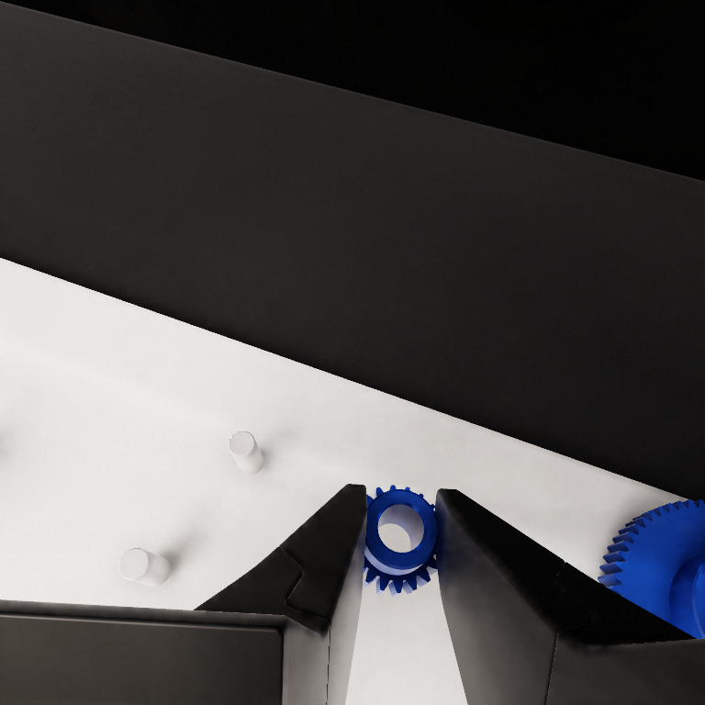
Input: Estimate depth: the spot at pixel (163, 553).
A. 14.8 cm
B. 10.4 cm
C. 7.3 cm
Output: A
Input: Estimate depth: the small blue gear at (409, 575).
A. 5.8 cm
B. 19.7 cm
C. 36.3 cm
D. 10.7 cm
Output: D
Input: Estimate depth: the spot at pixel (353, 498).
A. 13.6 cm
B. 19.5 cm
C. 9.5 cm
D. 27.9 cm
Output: C
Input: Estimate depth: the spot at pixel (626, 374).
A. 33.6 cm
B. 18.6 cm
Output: B
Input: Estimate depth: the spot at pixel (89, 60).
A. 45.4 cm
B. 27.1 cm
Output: B
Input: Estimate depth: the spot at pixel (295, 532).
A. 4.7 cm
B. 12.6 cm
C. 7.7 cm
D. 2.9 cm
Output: C
